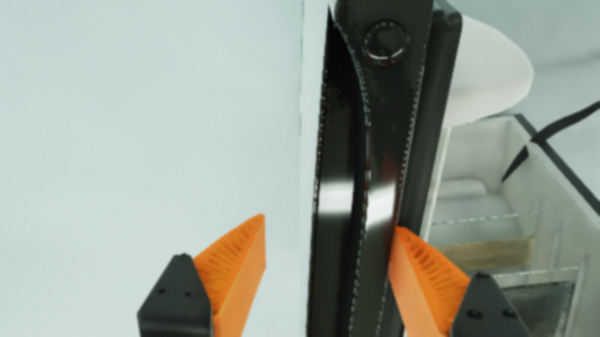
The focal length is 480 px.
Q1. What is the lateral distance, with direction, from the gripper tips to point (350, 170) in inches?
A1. The lateral offset of point (350, 170) from the gripper fingertips is 0.3 inches to the right.

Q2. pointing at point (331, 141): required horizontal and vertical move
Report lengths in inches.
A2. The horizontal and vertical correction to target point (331, 141) is 0.0 inches to the right and 1.5 inches up.

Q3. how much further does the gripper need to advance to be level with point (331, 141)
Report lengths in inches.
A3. Measured along the approach axis, the fingertips are short of point (331, 141) by 0.5 inches.

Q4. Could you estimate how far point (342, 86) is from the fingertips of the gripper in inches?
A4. From the fingertips, the distance to point (342, 86) comes to 2.5 inches.

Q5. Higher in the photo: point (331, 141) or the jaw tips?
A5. Point (331, 141) is higher in the photo.

